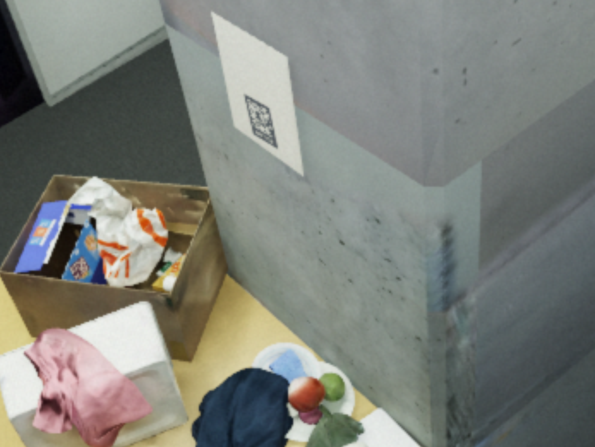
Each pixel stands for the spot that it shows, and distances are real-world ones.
the point at (383, 146) distance from the point at (374, 285): 39 centimeters
point-to-point distance the white box at (117, 336)–the dark blue cloth at (252, 396): 34 centimeters
farther target (the pink cloth at (95, 387), the crumpled bag at (122, 238)): the crumpled bag
